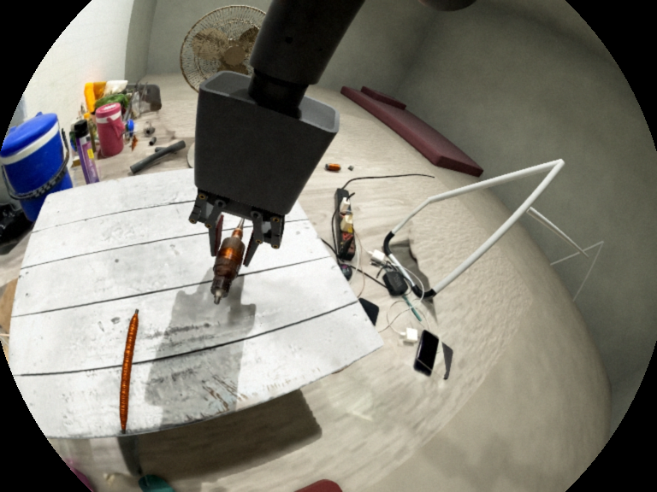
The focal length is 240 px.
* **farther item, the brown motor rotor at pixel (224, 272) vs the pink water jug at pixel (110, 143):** pink water jug
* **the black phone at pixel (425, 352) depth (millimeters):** 659
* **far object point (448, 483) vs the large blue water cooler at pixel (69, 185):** large blue water cooler at pixel (69, 185)
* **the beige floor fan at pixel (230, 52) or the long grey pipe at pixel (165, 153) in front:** beige floor fan
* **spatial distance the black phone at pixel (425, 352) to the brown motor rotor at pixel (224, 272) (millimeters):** 666
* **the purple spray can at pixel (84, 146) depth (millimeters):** 442
